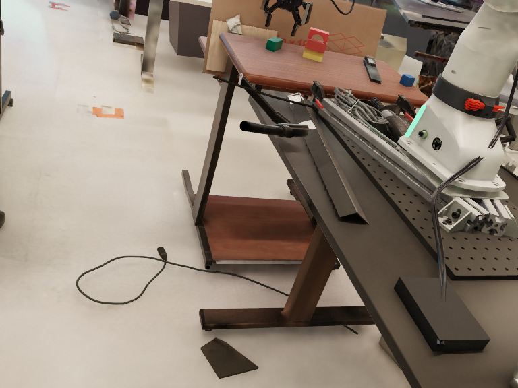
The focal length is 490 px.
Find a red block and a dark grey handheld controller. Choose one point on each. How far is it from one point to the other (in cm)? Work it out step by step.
Red block: pixel (315, 45), depth ≈ 148.6 cm
Dark grey handheld controller: pixel (395, 124), depth ≈ 113.6 cm
Difference in the image plane ≈ 32.0 cm
Depth difference = 148.6 - 113.6 = 35.0 cm
Distance = √(difference in the image plane² + depth difference²) = √(32.0² + 35.0²) = 47.4 cm
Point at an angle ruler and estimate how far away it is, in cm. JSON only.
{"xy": [371, 71], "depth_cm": 154.0}
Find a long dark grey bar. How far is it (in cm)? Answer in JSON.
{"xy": [327, 158], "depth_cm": 95.4}
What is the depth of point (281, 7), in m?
1.434
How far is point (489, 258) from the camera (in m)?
0.808
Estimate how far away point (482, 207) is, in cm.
86.8
